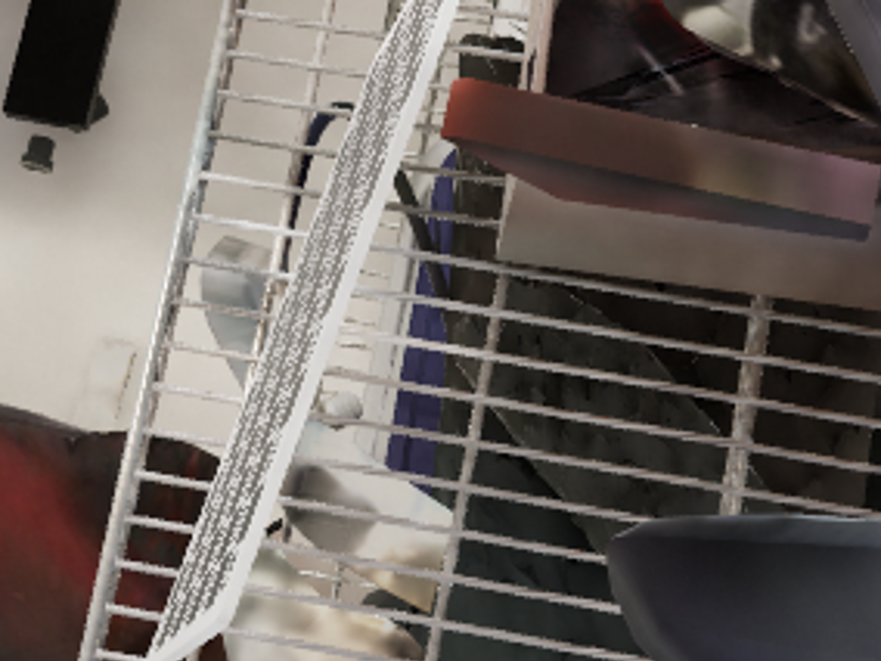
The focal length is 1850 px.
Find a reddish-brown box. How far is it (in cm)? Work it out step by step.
Pixel: (559, 150)
Opposite edges: (443, 123), (874, 215)
Size in the image = √((874 − 443)² + (215 − 123)²) = 441 px
Actual size ≈ 14.0 cm
Distance from the camera = focal length × actual size / size in the image = 1850 × 14.0 / 441 = 58.7 cm
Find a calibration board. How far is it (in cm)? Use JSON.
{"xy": [370, 144], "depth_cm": 67.3}
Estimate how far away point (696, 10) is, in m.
0.624
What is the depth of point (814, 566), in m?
0.534
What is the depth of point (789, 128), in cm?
65.2
